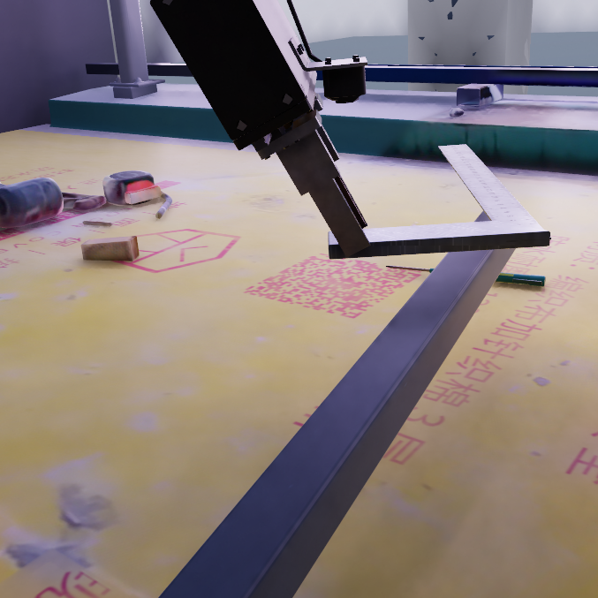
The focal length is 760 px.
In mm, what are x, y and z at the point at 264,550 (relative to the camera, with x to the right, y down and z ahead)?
(-13, 92, 278)

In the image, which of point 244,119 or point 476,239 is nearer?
point 244,119

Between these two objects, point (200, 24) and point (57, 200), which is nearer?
point (200, 24)

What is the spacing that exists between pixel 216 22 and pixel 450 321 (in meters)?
0.217

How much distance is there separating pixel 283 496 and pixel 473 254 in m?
0.284

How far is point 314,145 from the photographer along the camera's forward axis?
0.434 m

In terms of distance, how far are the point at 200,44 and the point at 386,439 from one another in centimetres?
21.3

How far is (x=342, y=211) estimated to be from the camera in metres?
0.451

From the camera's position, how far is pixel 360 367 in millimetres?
400

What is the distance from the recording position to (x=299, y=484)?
0.312 metres

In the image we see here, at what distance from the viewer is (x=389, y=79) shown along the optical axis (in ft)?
4.866

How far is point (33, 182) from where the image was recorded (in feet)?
3.516

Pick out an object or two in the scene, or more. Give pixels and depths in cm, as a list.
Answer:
- small wooden block (103, 246): 90.7 cm
- cordless drill (30, 195): 105.6 cm
- dark grey metal bar (283, 510): 29.8 cm
- grey steel square ruler (520, 233): 46.2 cm
- tape measure (128, 186): 113.7 cm

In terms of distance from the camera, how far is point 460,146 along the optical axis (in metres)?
0.731

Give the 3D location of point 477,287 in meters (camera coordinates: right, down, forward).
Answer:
(0.119, -0.008, 0.511)

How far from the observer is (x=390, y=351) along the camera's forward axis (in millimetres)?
413

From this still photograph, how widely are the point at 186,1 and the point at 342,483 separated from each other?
23.5 centimetres

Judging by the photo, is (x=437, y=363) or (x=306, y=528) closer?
(x=306, y=528)
